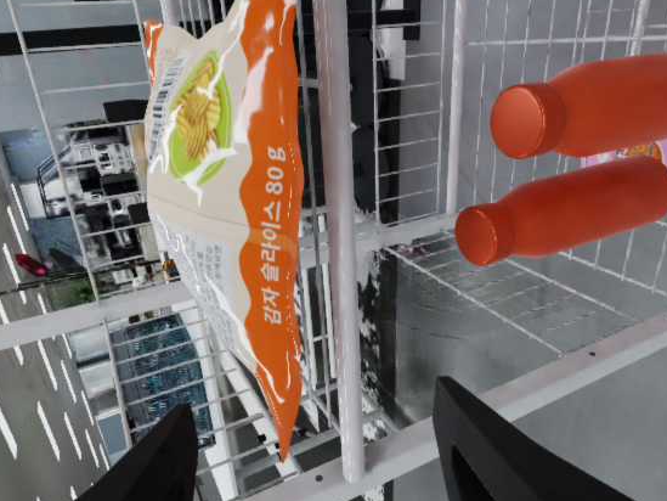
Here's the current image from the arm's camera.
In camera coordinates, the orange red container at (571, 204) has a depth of twenty-nine centimetres.
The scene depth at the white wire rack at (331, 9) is fifteen centimetres.
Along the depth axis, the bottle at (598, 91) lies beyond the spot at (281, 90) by ten centimetres.
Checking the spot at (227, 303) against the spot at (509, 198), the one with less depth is the spot at (227, 303).
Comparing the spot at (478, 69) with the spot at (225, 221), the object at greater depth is the spot at (478, 69).
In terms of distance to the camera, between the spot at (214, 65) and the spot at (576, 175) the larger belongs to the spot at (576, 175).
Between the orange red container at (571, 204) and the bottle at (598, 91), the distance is seven centimetres.
